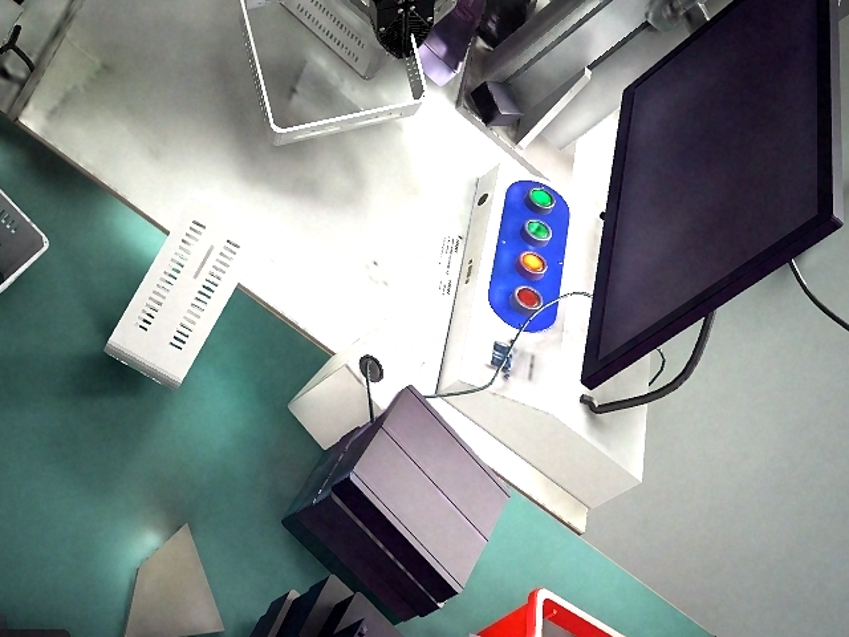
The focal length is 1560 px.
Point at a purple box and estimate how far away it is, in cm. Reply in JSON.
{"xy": [406, 467], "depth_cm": 119.6}
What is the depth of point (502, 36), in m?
1.815
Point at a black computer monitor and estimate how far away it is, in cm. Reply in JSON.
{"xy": [711, 215], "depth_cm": 130.9}
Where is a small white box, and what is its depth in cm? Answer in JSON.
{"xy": [337, 380], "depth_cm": 124.1}
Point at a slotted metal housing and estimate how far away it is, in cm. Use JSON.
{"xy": [350, 124], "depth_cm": 136.4}
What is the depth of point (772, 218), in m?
1.223
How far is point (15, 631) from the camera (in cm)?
98.0
